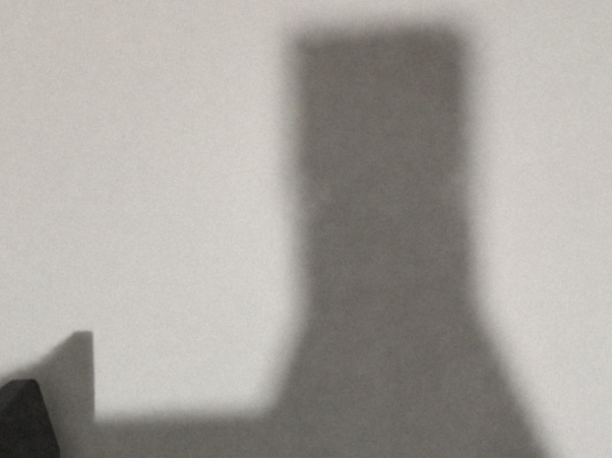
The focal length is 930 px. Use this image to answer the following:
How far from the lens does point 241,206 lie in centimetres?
13.3

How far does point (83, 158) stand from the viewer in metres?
0.135

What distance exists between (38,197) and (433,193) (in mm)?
57

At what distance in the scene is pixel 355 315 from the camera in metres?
0.131

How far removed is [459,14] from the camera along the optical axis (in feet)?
0.436

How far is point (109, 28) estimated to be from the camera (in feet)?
0.445

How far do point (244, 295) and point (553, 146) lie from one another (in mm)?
49

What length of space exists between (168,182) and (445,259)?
41mm

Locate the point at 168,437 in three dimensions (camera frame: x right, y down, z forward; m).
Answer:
(-0.019, 0.029, 0.132)

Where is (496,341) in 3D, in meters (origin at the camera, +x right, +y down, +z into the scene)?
(0.027, 0.016, 0.130)

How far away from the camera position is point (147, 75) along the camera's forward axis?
13.5 cm

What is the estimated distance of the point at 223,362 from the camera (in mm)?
132

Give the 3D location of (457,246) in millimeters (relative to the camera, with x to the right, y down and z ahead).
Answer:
(21, 2, 131)

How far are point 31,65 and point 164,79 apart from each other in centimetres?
2.0

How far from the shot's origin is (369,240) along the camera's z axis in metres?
0.132

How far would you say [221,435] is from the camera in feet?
0.431

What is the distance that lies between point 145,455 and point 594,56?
8.5 cm
